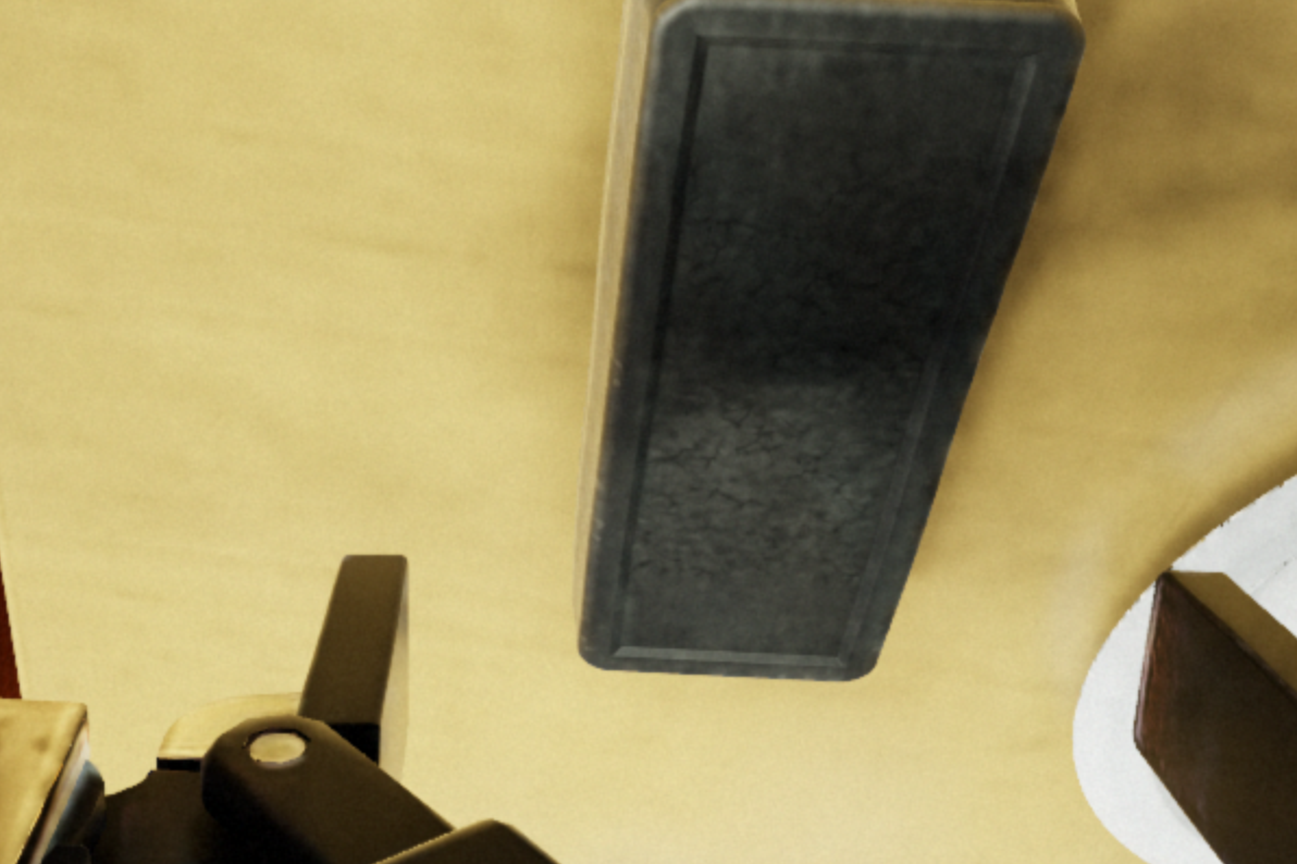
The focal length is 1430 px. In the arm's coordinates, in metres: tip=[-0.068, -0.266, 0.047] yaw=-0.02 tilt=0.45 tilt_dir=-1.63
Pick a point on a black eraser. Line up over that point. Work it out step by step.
Black eraser: at (771, 460)
Where the gripper would land: (728, 378)
Gap right in the image ≈ 0.008 m
Gap up in the image ≈ -0.016 m
Image right, in the arm's axes = (cos(yaw), sin(yaw)) = (cos(-0.02), sin(-0.02)) = (1.000, -0.020)
Image up, in the arm's axes = (-sin(yaw), cos(yaw)) = (0.020, 1.000)
Move = gap right × image right + gap up × image up = 0.008 × (1.000, -0.020) + (-0.016) × (0.020, 1.000) = (0.008, -0.016) m
Goal = tip + move = (-0.068, -0.266) + (0.008, -0.016) = (-0.060, -0.282) m
Distance to move = √(0.008² + (-0.016)²) = 0.018 m
Lined up already (within 0.02 m)? 0.018 < 0.02, so yes
